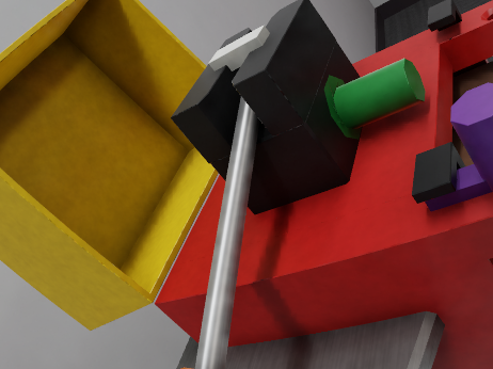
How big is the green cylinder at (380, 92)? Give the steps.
Actual span ≈ 3.3 cm
Edges: (336, 111), (420, 77)
Span in pixels = √((420 − 336)² + (111 − 77)²) = 91 px
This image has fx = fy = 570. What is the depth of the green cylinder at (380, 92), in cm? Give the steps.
Depth = focal length × actual span / span in pixels = 570 × 3.3 / 91 = 20.7 cm
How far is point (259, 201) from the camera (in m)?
0.212
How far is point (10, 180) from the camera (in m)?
0.188
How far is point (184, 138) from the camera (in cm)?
33.3
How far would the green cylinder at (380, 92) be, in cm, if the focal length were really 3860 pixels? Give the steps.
Depth = focal length × actual span / span in pixels = 3860 × 3.3 / 91 = 140.0 cm
